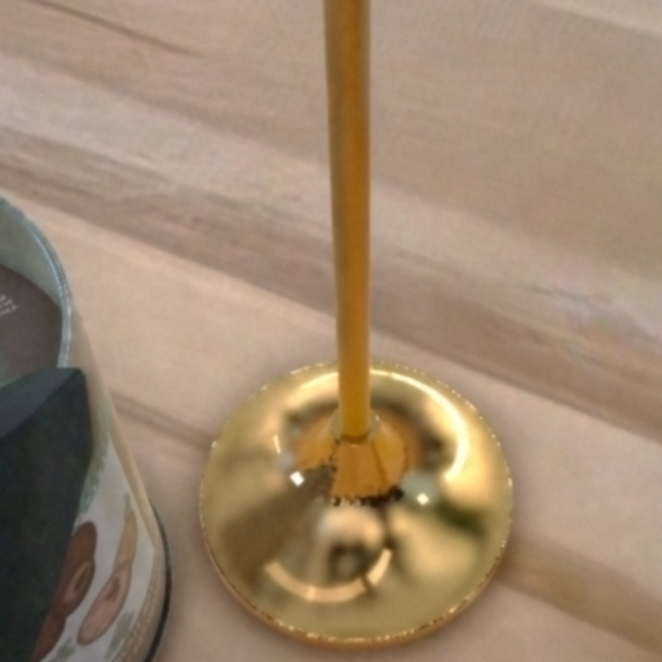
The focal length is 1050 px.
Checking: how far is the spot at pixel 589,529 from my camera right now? It's about 8.8 inches away.
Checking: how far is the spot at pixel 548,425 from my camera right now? It's about 9.4 inches away.
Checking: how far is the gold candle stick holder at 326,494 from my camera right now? It's about 8.3 inches away.
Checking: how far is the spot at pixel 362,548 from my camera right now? It's about 8.3 inches away.
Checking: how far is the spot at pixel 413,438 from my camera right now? It's about 8.8 inches away.
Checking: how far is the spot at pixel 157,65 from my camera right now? It's about 12.5 inches away.
